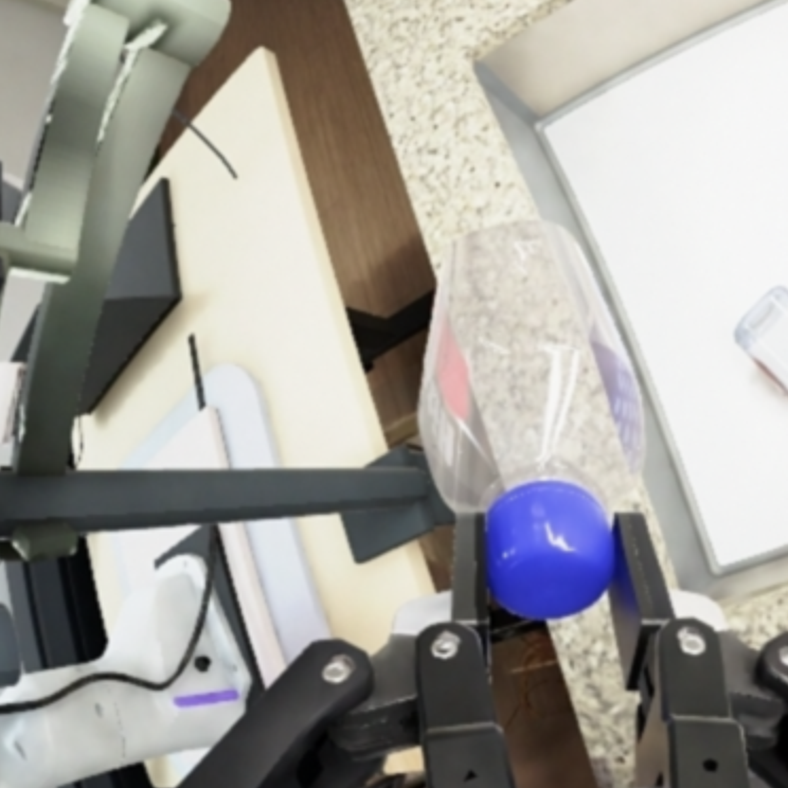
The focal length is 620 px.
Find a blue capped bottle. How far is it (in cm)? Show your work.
Position in the image: (507, 365)
Edge pixels: (423, 367), (633, 367)
Size in the image = 633 − 423 = 210 px
Real size ≈ 5.9 cm
Depth = focal length × real size ÷ size in the image = 620 × 5.9 ÷ 210 = 17.4 cm
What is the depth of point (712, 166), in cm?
51.8
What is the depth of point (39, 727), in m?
0.416
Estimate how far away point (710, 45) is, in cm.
50.4
